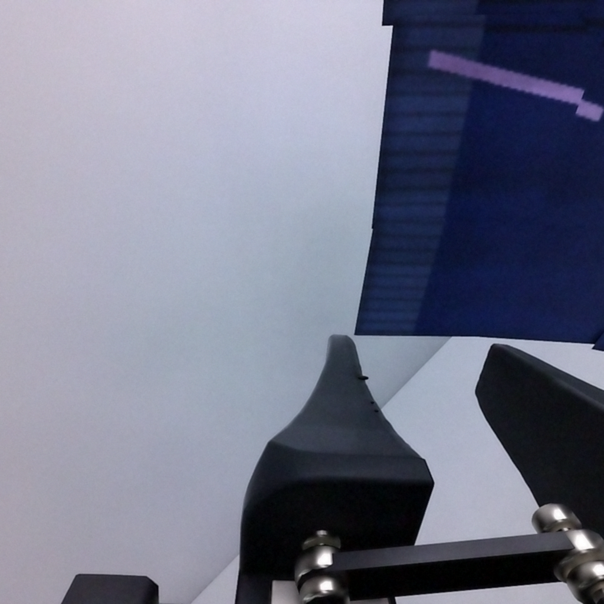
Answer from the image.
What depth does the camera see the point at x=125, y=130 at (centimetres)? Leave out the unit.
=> 39.9
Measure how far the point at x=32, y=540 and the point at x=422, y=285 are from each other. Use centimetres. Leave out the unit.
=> 77.0
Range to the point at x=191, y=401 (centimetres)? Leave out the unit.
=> 55.0
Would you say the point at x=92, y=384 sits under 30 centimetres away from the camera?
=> No.
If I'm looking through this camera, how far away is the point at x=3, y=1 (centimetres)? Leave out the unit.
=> 34.0
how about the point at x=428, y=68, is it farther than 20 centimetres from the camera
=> No.
